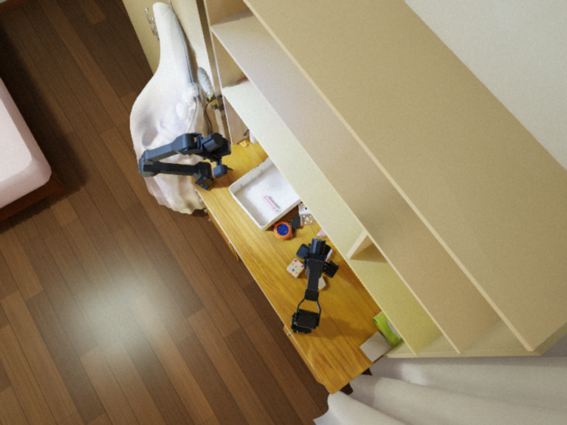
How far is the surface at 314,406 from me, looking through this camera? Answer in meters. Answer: 2.44
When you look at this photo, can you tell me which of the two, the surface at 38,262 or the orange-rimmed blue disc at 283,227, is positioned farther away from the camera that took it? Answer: surface at 38,262
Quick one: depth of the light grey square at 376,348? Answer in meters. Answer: 1.82
